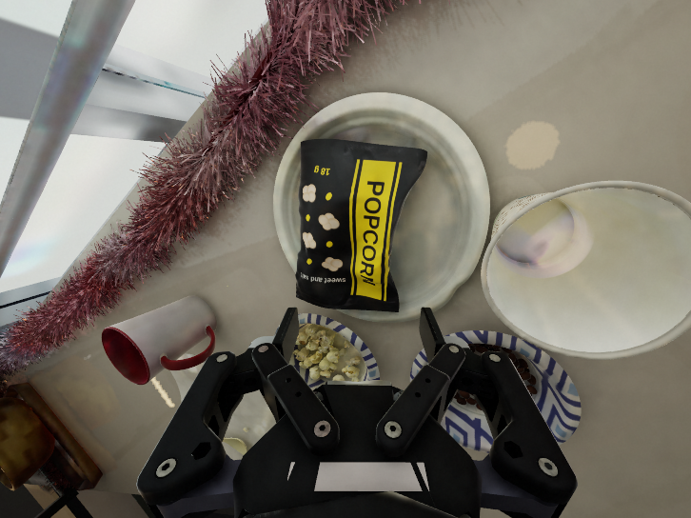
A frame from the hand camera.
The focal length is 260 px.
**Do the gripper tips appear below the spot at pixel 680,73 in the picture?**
yes

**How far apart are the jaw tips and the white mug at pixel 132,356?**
about 0.388 metres

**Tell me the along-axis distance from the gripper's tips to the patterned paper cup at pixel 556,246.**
about 0.040 metres

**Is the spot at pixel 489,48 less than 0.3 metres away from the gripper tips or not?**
yes

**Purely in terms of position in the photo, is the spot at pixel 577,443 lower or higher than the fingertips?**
lower

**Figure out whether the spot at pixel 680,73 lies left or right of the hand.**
right

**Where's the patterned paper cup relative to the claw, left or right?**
right

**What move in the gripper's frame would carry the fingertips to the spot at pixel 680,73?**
0.208 metres to the right; 0.153 metres up; 0.040 metres forward

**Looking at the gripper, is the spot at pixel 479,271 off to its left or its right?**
right

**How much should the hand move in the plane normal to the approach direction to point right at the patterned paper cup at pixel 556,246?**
0.164 metres to the right; 0.034 metres up

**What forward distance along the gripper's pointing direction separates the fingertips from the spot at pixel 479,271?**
about 0.064 metres

